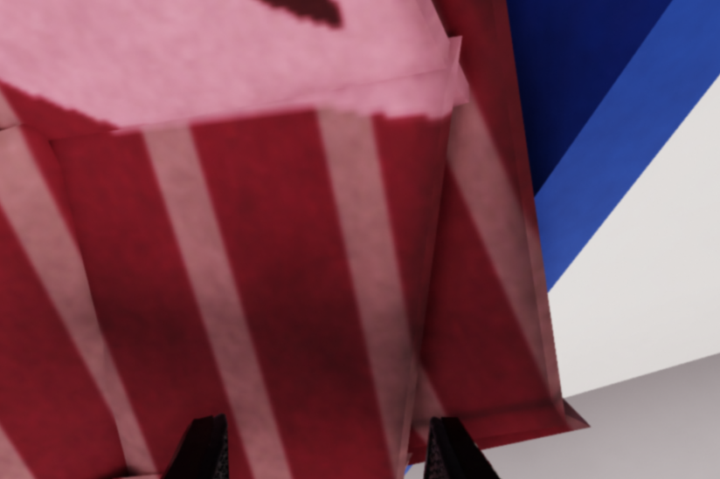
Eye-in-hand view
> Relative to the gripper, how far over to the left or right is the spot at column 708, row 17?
Looks like 50 millimeters to the right.
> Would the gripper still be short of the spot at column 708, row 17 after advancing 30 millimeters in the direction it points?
nope
